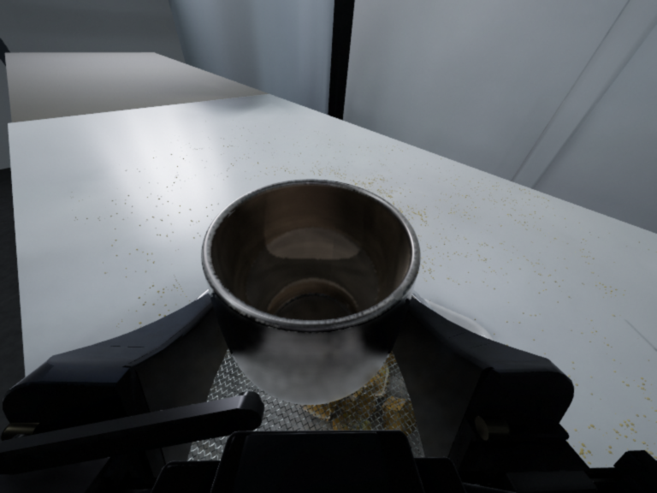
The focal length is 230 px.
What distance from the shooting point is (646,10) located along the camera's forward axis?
513 millimetres

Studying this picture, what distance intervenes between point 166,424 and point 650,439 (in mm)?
316

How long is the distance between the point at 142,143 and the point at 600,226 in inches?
33.88

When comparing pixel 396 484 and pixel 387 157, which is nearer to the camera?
pixel 396 484

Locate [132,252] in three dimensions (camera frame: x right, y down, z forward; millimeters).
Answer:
(-228, 7, 271)

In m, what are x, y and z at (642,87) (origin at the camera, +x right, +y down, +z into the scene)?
(0.754, -0.380, 0.558)

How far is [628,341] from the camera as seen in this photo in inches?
8.97

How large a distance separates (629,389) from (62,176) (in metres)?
0.749

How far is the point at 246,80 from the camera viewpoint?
5.241ft

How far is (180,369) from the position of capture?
6.9 cm

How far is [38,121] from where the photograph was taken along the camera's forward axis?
54.8 centimetres

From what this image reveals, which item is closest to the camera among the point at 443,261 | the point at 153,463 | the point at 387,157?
the point at 153,463

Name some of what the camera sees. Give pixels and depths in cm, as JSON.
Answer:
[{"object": "metal cup", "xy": [302, 285], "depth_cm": 14.1}]

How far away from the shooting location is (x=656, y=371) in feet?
0.684

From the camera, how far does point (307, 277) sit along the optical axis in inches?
5.49

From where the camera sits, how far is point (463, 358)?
0.201 ft

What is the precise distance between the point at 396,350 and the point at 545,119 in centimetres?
95.2

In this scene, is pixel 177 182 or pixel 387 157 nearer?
pixel 177 182
